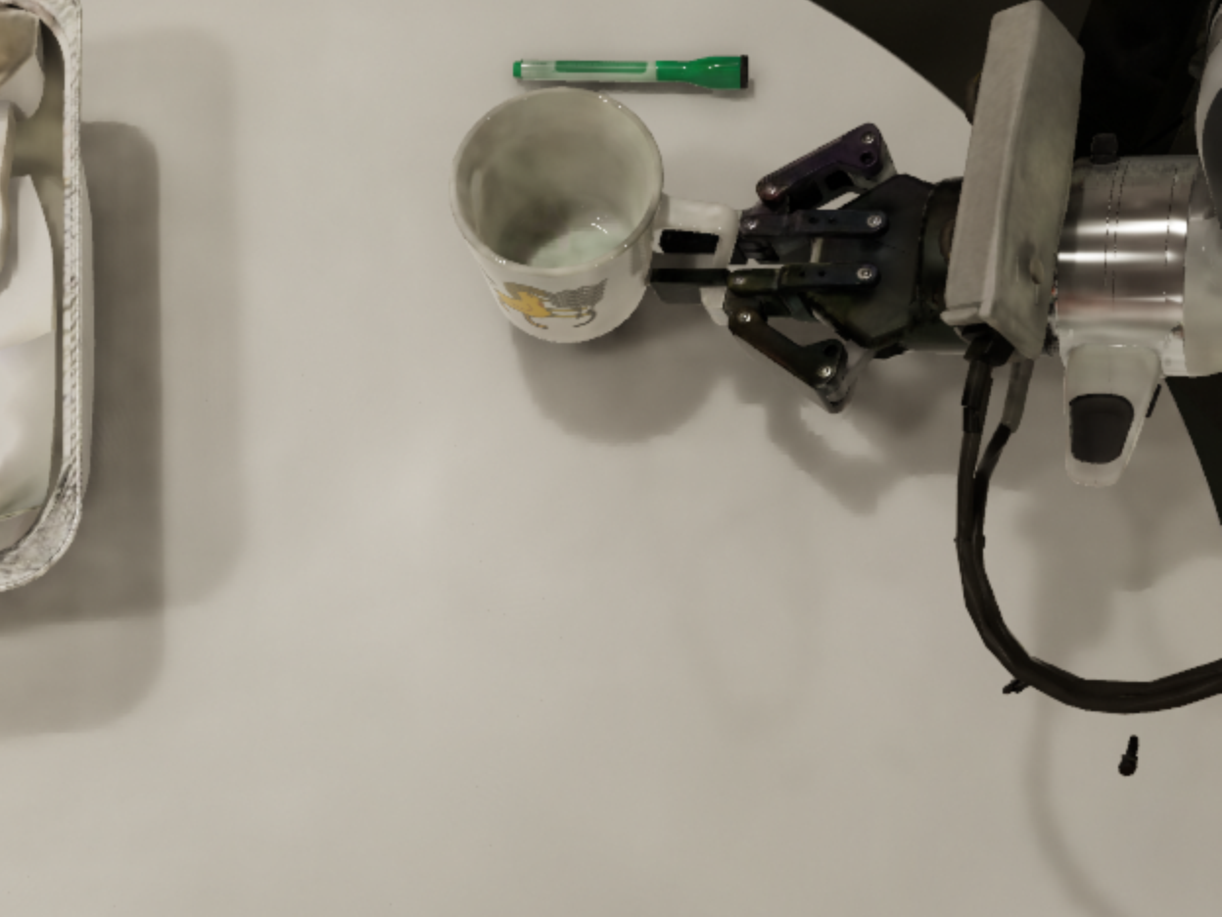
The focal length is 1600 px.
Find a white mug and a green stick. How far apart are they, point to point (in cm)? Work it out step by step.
White mug: at (580, 218), depth ≈ 77.9 cm
Green stick: at (643, 69), depth ≈ 82.7 cm
Gap across the image ≈ 9.2 cm
Depth gap = 82.7 - 77.9 = 4.8 cm
Distance = √(gap across the image² + depth gap²) = √(9.2² + 4.8²) = 10.4 cm
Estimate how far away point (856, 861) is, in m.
0.684
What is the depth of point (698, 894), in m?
0.688
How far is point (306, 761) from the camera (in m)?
0.732
